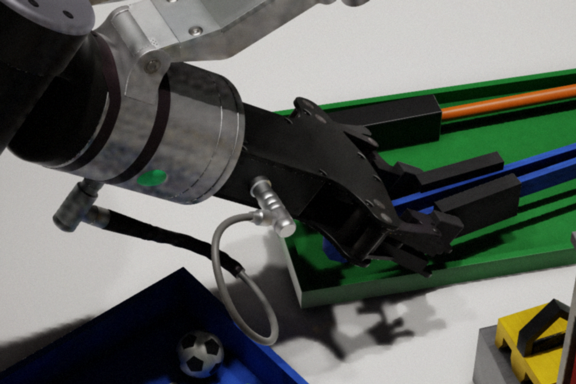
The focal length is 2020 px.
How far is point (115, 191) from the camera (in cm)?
100.4
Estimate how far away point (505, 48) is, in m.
1.092
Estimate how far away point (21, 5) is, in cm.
73.0
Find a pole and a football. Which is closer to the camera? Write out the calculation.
Pole: pixel (409, 119), depth ≈ 101.5 cm
Football: pixel (202, 359), depth ≈ 90.4 cm
Compare the depths: 90.4 < 101.5
Closer to the camera: football
